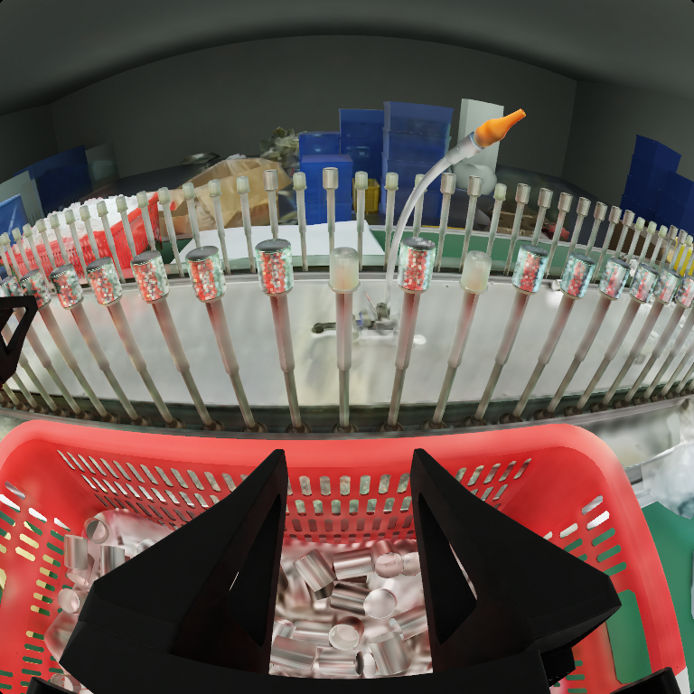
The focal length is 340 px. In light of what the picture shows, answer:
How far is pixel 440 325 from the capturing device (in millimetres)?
509

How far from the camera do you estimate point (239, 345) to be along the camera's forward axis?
46.6cm

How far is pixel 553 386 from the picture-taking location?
15.86 inches

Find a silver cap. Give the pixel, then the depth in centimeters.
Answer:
(208, 267), 21.5 centimeters

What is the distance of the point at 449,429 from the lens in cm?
34.0

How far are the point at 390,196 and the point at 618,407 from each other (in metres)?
0.50

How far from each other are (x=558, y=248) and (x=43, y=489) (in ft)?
4.65

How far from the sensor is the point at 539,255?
0.23m

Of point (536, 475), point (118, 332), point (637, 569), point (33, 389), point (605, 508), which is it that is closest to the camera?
point (637, 569)

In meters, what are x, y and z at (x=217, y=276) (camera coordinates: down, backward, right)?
(-0.050, -0.224, -0.092)

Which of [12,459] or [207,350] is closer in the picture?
[12,459]

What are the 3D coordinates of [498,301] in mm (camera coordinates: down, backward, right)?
(-84, -574, 279)

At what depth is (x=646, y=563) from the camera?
12.3 cm

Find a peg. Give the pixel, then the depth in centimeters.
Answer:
[389, 185], 51.9 centimeters

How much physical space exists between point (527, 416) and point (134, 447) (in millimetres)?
451

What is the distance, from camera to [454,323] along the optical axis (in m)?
0.51

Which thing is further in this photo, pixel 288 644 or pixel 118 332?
pixel 118 332

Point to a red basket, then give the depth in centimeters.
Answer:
(556, 482), 22.6 centimeters

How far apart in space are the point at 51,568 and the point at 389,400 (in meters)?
0.42

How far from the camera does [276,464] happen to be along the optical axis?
93mm
